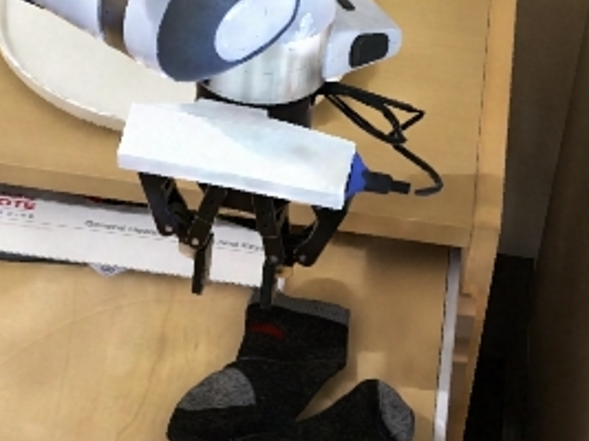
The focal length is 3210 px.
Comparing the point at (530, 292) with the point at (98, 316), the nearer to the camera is the point at (98, 316).
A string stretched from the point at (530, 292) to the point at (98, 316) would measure 3.4 feet.
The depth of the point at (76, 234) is 7.1 feet.
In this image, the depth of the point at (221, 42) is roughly 5.9 feet.
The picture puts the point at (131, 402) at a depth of 6.7 feet.
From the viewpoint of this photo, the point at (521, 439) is 9.5 feet away.
